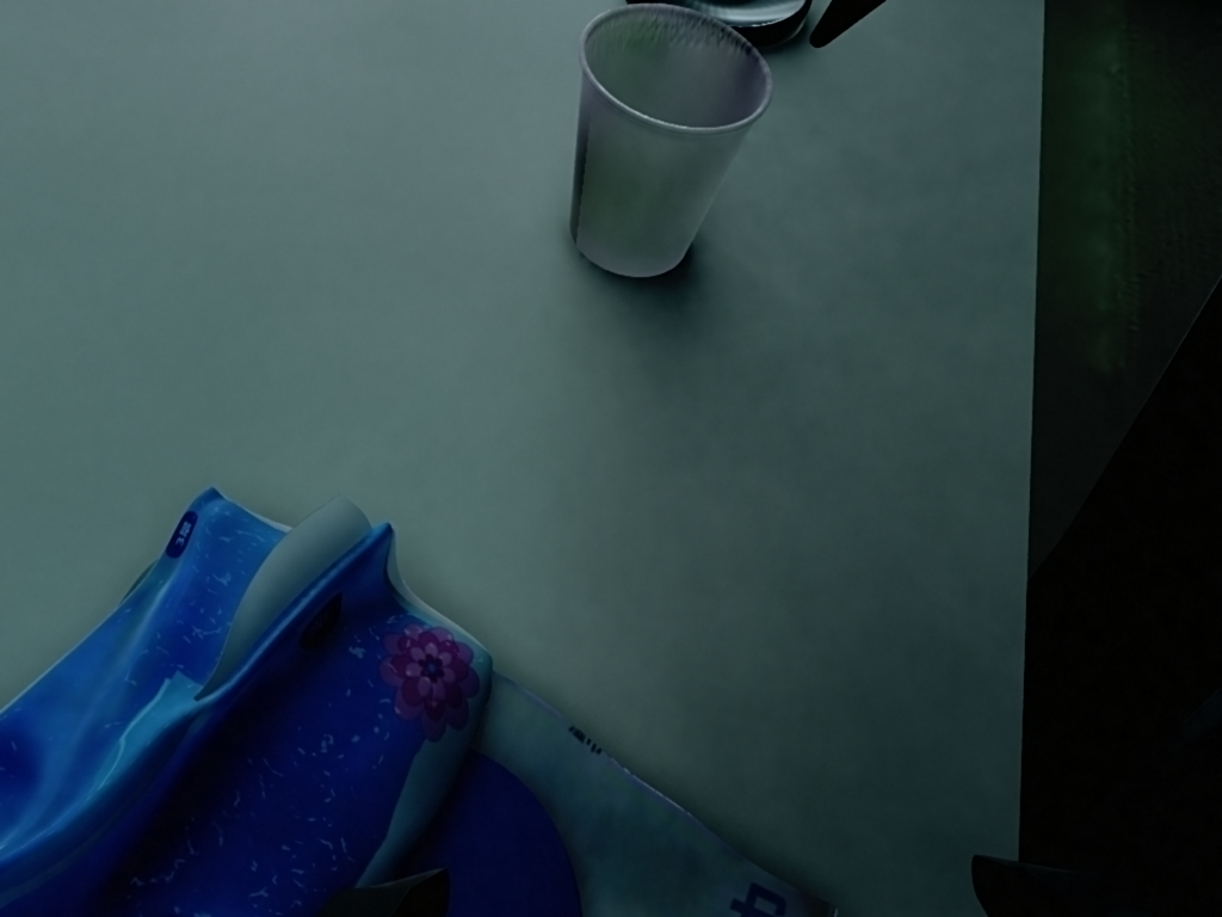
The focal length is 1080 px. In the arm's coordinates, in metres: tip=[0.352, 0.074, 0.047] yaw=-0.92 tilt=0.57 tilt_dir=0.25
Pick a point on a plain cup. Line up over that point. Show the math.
Plain cup: pixel (661, 78)
Where the gripper would land: below the image
Offset right in the image ~ 0.015 m
Offset up in the image ~ 0.319 m
Image right, in the arm's axes = (cos(yaw), sin(yaw)) = (cos(-0.92), sin(-0.92)) = (0.606, -0.796)
Image up, in the arm's axes = (-sin(yaw), cos(yaw)) = (0.796, 0.606)
Move = offset right * image right + offset up * image up = 0.015 * (0.606, -0.796) + 0.319 * (0.796, 0.606) = (0.263, 0.181) m
Target = tip + move = (0.352, 0.074) + (0.263, 0.181) = (0.615, 0.255) m
Length of the move = sqrt(0.263**2 + 0.181**2) = 0.319 m
Lined up to begin with (within 0.02 m)? 0.319 >= 0.02, so no
